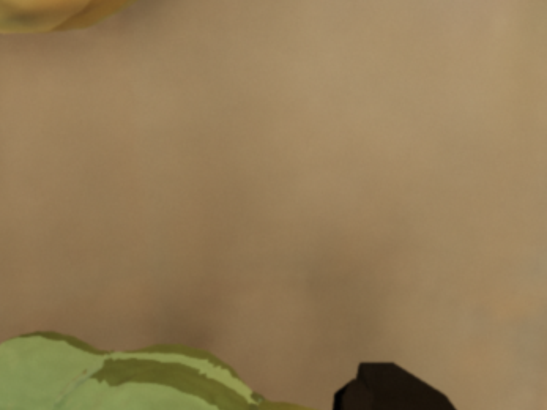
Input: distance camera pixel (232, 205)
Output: 13.4 cm
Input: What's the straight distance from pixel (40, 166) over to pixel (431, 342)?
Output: 6.2 cm
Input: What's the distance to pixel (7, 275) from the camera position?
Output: 13.8 cm
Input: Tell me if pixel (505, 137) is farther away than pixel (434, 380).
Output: No
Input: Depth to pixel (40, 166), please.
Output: 12.9 cm
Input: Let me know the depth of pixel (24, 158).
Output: 12.8 cm
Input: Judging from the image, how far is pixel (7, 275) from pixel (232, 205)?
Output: 3.3 cm
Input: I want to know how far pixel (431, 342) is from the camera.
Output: 14.8 cm
